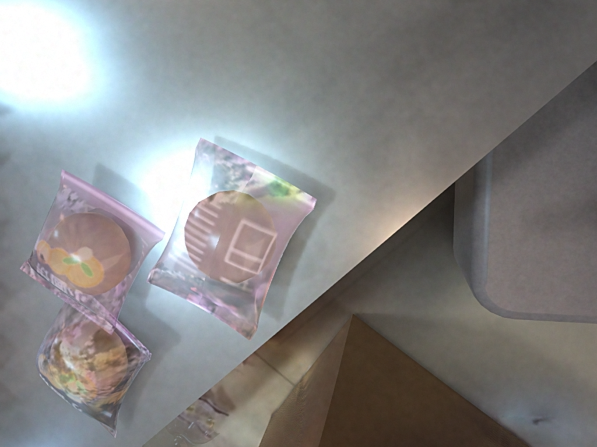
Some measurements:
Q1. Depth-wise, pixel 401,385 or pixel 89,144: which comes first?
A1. pixel 89,144

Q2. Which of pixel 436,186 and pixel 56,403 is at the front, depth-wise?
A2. pixel 436,186

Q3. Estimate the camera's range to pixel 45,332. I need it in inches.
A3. 11.7

